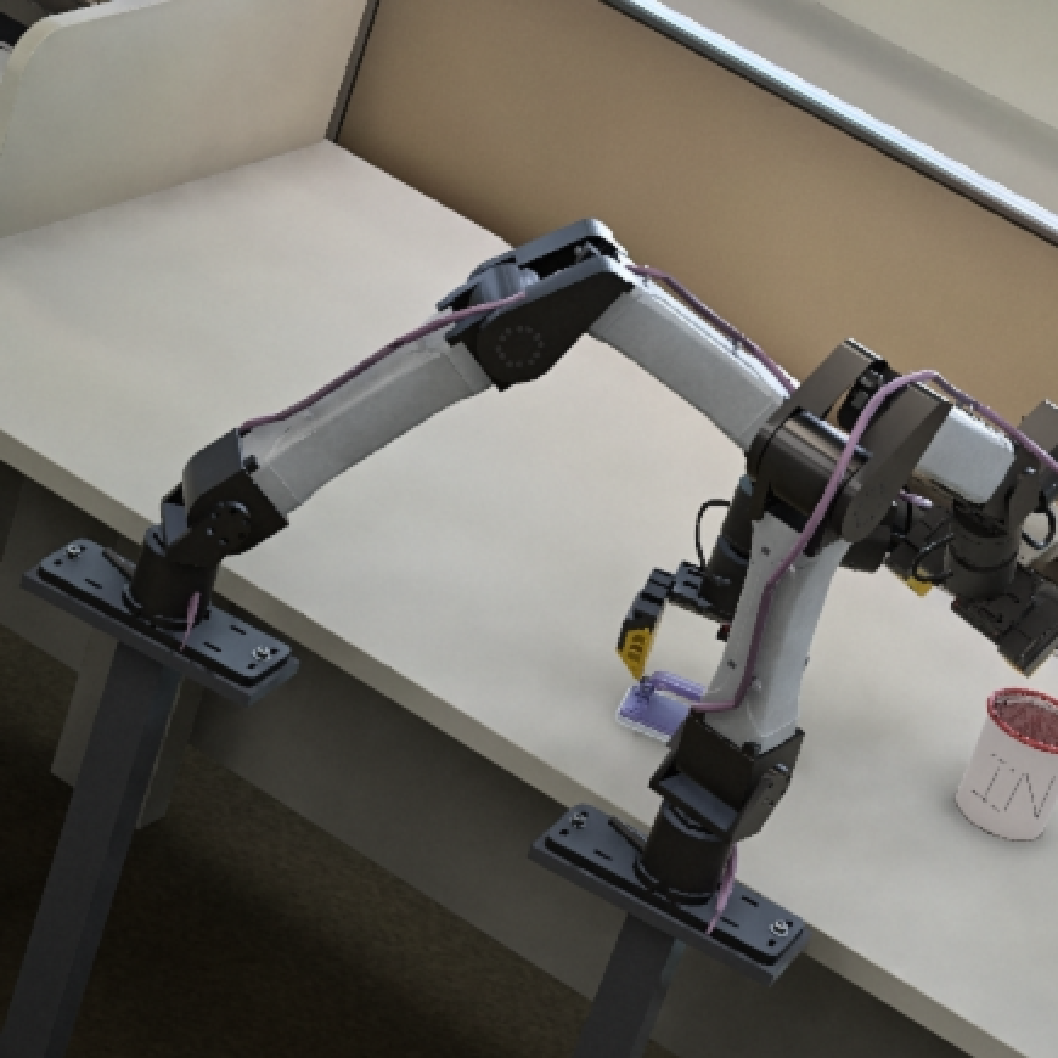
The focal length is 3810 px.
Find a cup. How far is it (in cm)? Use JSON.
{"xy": [1022, 781], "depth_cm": 312.7}
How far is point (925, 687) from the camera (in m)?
3.343
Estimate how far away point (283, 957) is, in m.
4.134
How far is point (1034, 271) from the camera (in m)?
3.625
